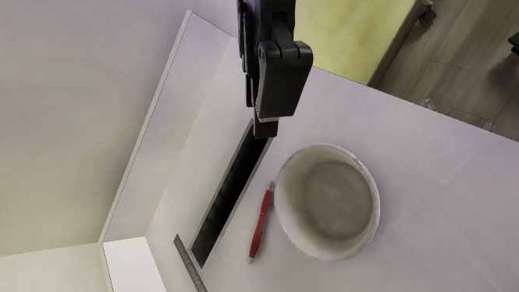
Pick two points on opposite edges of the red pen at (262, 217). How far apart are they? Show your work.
Real span ~ 14.0 cm
Opposite edges: (251, 263), (271, 181)
Apparent span = sqrt((271 - 251)**2 + (263 - 181)**2) = 84 px
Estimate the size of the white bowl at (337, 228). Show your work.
Real span ~ 12.8 cm
Opposite edges: (327, 143), (327, 263)
Apparent span = 263 - 143 = 120 px
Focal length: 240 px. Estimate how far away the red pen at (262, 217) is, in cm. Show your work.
Depth = focal length * real span / apparent span = 240 * 14.0 / 84 = 40.0 cm
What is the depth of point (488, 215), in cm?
22.1
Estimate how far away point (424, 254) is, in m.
0.247
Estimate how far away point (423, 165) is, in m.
0.260
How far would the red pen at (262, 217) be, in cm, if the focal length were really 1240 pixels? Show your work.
Depth = focal length * real span / apparent span = 1240 * 14.0 / 84 = 206.7 cm
